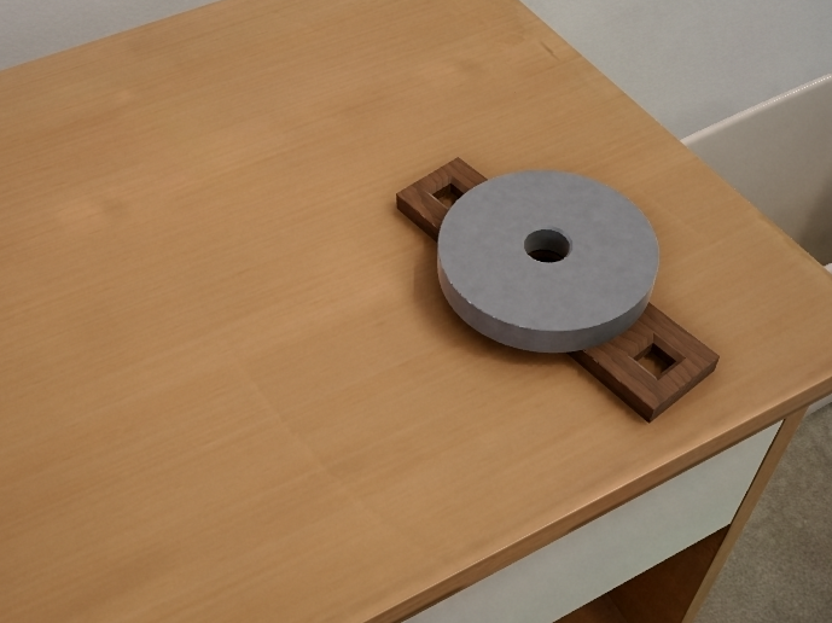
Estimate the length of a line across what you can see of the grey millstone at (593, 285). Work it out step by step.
Actual size ≈ 13.4 cm
Edges: (408, 186), (713, 350)
Size in pixels = √((713 - 408)² + (350 - 186)²) = 346 px
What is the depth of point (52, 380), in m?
0.344
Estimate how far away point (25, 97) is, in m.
0.457
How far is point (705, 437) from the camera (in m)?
0.314
